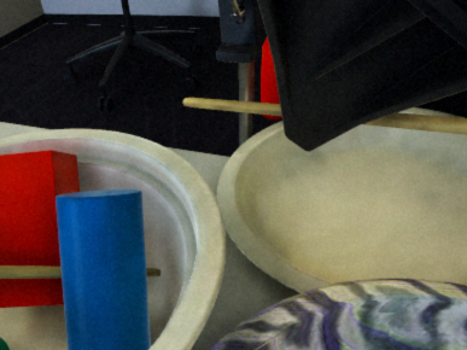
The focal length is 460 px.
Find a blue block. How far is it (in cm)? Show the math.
Pixel: (117, 309)
Edge pixels: (62, 285), (147, 279)
Span in the image = √((147 − 62)² + (285 − 279)²) = 85 px
Real span ≈ 2.8 cm
Depth = focal length × real span ÷ span in the image = 460 × 2.8 ÷ 85 = 15.2 cm
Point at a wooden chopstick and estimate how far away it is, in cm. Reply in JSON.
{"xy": [16, 272], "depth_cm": 16.8}
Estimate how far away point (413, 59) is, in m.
0.13
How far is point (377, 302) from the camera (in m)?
0.14
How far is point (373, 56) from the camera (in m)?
0.13
